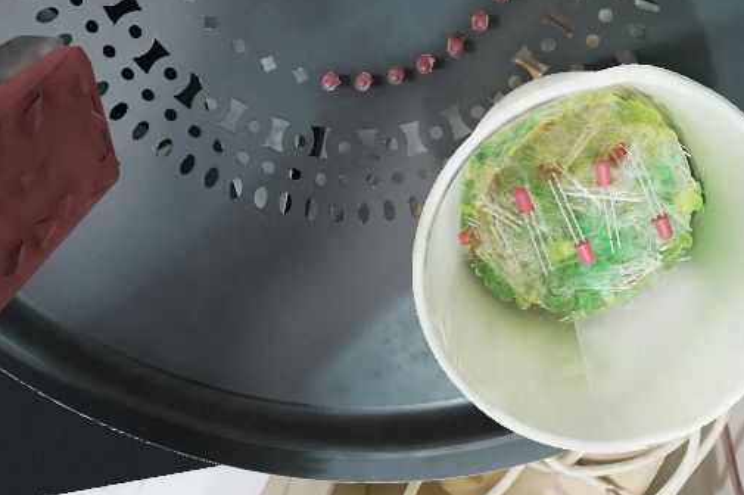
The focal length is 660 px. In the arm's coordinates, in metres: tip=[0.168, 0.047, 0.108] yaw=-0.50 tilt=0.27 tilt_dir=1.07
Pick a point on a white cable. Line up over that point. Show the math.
White cable: at (556, 466)
Going straight down, the gripper lands at: (468, 27)
Gap right in the image ≈ 0.069 m
Gap up in the image ≈ -0.303 m
Image right, in the arm's axes = (cos(yaw), sin(yaw)) = (cos(-0.50), sin(-0.50)) = (0.878, -0.479)
Image up, in the arm's axes = (-sin(yaw), cos(yaw)) = (0.479, 0.878)
Move = gap right × image right + gap up × image up = 0.069 × (0.878, -0.479) + (-0.303) × (0.479, 0.878) = (-0.085, -0.299) m
Target = tip + move = (0.168, 0.047) + (-0.085, -0.299) = (0.083, -0.252) m
Distance to move = √((-0.085)² + (-0.299)²) = 0.311 m
Lined up before the move (within 0.02 m)? 0.311 ≥ 0.02, so no
